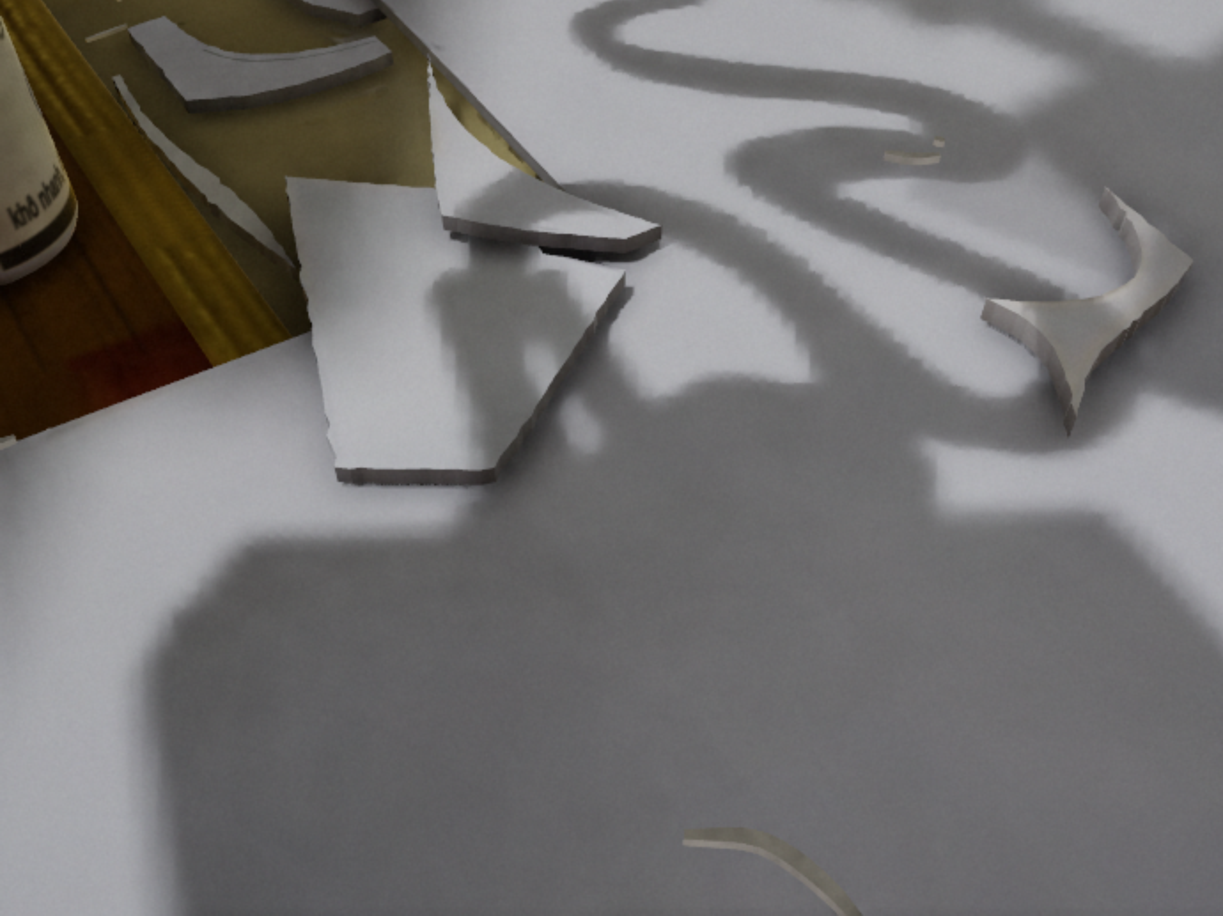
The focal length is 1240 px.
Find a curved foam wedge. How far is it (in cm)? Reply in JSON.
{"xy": [467, 165], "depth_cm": 32.2}
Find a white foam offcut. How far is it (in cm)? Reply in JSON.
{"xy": [488, 323], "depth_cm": 28.6}
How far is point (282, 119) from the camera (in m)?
0.369
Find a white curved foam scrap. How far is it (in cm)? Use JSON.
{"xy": [188, 66], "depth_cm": 37.9}
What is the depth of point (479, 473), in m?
0.254
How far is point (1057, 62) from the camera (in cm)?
39.8
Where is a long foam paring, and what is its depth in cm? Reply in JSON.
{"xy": [217, 201], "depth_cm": 33.0}
